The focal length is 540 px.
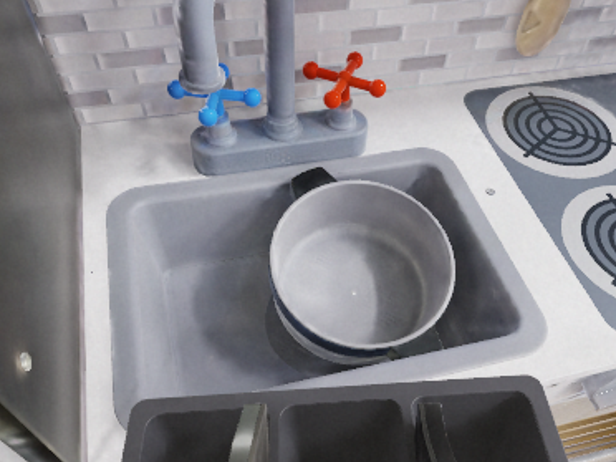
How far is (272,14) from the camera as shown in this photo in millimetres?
335

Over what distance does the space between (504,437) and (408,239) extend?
23.5 cm

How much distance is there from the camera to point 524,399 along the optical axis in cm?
17.2

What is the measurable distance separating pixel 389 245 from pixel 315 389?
0.853 feet

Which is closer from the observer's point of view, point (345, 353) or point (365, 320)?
point (345, 353)

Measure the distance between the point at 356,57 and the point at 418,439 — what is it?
1.000 ft

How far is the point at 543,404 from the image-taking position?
0.552ft

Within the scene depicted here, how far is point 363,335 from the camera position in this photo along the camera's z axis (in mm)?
390

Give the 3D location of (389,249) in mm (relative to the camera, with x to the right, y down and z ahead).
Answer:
(65, 15, 426)

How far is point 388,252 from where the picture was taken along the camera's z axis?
0.42 metres

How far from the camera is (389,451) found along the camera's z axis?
182 millimetres

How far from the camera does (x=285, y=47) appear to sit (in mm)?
351

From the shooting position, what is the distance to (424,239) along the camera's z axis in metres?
0.39

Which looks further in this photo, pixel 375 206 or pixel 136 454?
pixel 375 206

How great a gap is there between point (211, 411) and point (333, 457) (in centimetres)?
5.3

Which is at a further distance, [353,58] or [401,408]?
[353,58]

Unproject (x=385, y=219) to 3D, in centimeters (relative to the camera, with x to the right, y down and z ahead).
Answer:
(5.9, -0.8, 41.3)
